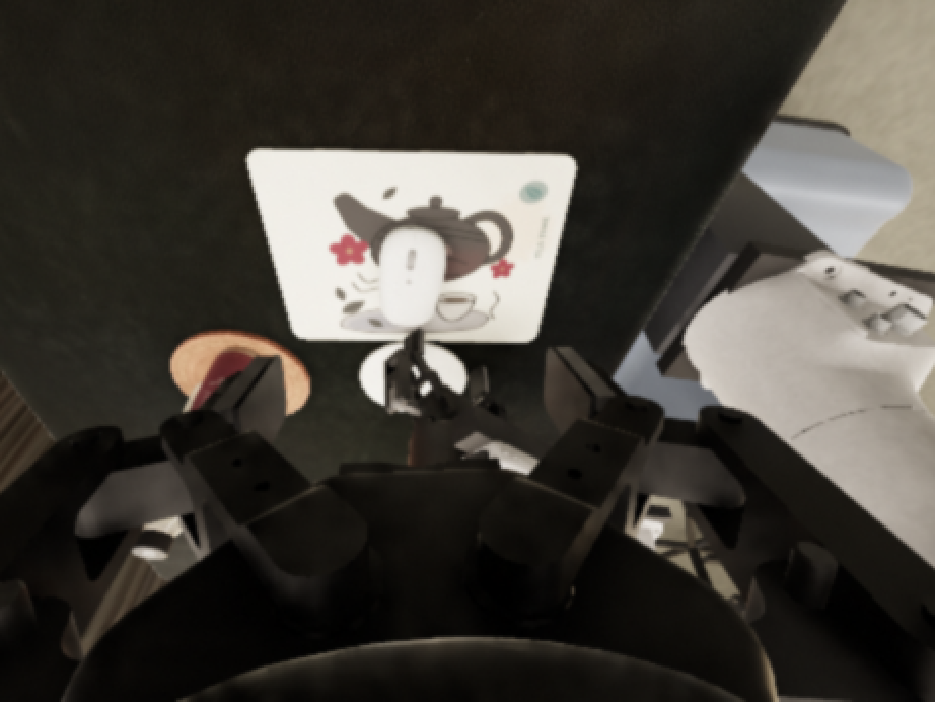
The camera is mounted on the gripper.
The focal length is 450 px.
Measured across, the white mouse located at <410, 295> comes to 5.7 cm.
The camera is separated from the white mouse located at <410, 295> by 40.9 cm.
